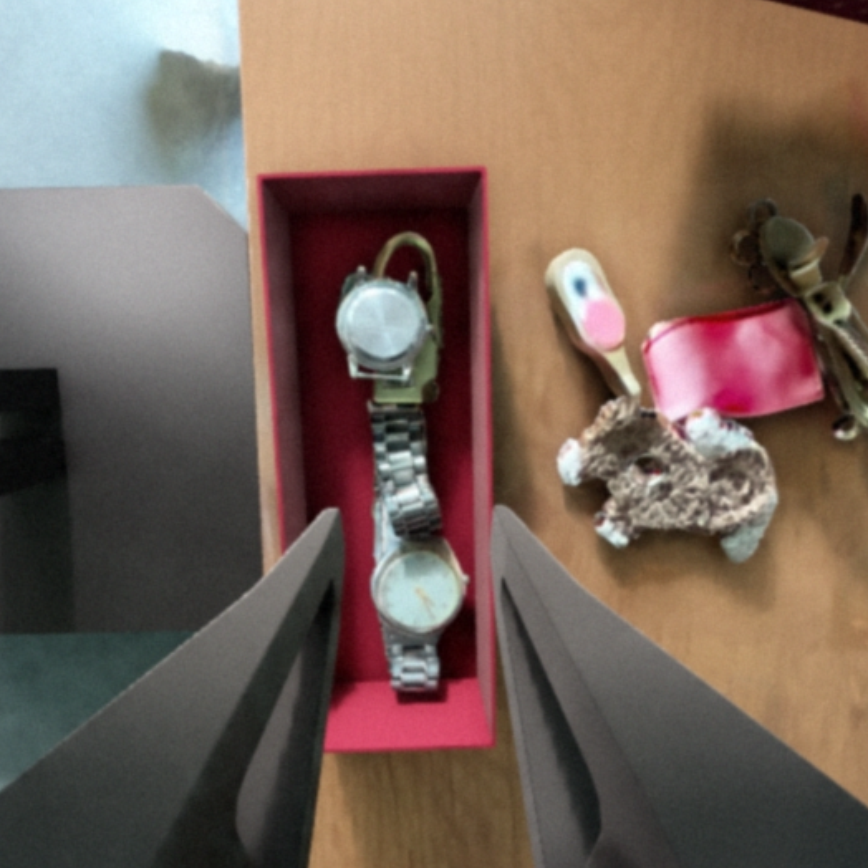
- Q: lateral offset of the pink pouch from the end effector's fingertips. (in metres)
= 0.106 to the right
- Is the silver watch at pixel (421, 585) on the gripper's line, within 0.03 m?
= no
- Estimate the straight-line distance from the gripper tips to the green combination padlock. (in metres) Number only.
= 0.067
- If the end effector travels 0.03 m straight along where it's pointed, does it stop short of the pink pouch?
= yes
